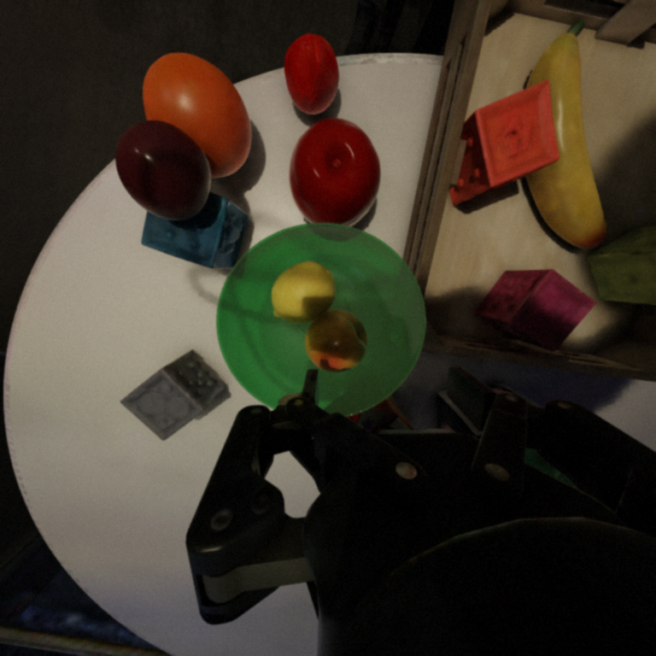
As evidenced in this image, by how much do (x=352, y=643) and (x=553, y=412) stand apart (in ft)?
0.38

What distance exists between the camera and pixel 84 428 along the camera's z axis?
27.9cm

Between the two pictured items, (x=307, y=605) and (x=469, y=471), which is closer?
(x=469, y=471)

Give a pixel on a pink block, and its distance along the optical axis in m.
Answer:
[529,299], 0.200 m

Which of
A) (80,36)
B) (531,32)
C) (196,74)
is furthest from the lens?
(80,36)

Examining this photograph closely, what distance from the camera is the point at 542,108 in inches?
6.67

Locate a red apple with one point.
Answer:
(317,170)

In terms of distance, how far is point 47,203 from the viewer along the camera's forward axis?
3.816 feet

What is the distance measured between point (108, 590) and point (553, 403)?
0.59m

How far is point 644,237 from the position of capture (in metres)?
0.22

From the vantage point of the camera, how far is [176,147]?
136mm

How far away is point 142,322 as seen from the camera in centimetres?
25.1

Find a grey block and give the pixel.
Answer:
(185, 377)

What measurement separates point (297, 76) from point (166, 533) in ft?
1.73

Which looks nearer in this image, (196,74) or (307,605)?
(196,74)

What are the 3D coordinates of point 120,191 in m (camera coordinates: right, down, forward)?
(-0.197, -0.129, 0.222)

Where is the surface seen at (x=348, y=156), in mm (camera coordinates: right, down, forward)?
(14, -117, 161)

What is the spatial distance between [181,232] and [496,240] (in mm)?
293

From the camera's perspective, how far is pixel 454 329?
260mm

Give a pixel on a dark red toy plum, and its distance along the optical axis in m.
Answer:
(160,149), 0.132 m

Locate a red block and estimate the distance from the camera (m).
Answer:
(522, 143), 0.175 m

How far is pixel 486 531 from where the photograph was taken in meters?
0.04
